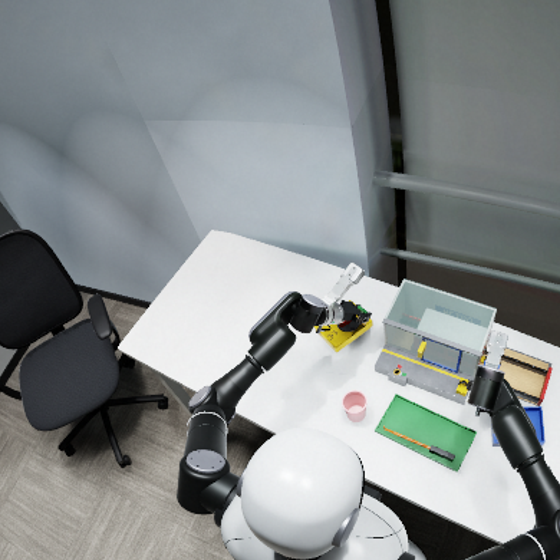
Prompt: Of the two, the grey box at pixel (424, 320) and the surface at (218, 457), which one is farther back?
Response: grey box at pixel (424, 320)

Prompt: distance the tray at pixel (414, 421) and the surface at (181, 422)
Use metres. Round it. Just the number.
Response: 1.3

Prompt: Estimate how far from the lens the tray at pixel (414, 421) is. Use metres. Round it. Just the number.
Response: 1.3

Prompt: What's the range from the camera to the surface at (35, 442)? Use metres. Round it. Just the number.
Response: 2.4

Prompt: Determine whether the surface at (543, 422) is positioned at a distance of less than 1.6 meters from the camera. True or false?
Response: True.

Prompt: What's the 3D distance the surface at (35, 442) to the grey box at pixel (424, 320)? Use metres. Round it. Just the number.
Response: 2.1

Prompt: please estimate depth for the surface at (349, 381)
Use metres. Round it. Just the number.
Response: 1.4

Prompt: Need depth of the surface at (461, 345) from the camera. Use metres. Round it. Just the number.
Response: 1.2

